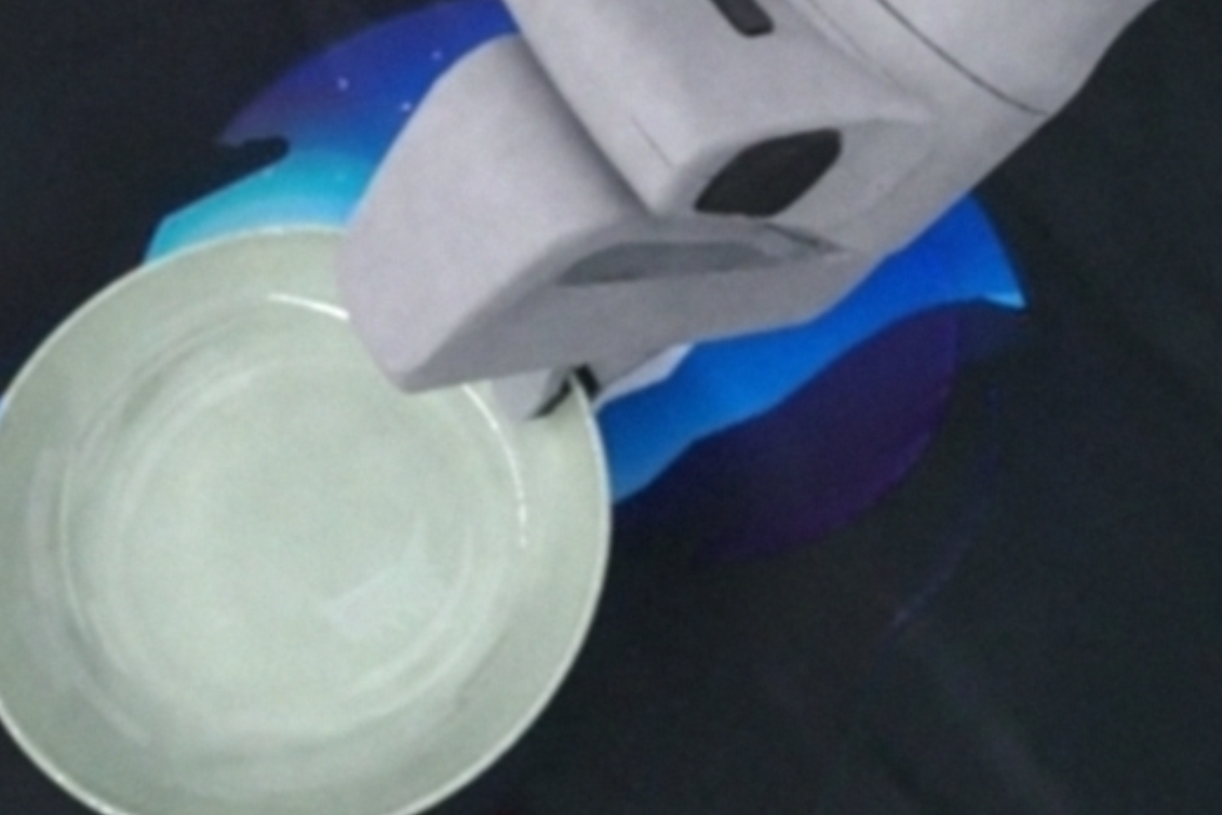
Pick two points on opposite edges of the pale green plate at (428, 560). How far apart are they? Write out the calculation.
Real size ≈ 19.8 cm
Edge pixels: (11, 387), (537, 716)
Size in the image = sqrt((537 - 11)^2 + (716 - 387)^2) = 620 px
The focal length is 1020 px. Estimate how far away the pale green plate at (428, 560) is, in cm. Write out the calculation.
Distance from the camera = focal length * real size / size in the image = 1020 * 19.8 / 620 = 32.6 cm
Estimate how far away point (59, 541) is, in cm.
33.3
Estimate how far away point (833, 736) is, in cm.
36.1
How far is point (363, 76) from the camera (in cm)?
45.1
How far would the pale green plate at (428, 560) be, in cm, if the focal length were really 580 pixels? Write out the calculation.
Distance from the camera = focal length * real size / size in the image = 580 * 19.8 / 620 = 18.5 cm
